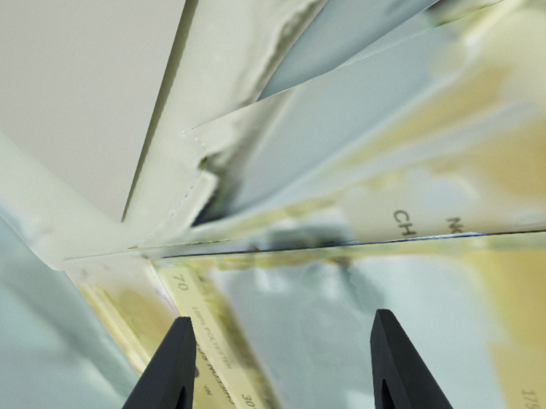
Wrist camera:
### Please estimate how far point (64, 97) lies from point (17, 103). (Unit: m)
0.052 m

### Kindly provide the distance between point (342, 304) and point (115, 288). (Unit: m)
0.218 m

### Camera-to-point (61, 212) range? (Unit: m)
0.393 m

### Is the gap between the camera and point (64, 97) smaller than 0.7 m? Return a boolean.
true

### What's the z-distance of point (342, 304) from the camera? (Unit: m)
0.278 m

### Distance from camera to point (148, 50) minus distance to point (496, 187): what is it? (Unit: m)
0.040 m

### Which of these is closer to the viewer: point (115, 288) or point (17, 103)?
point (17, 103)

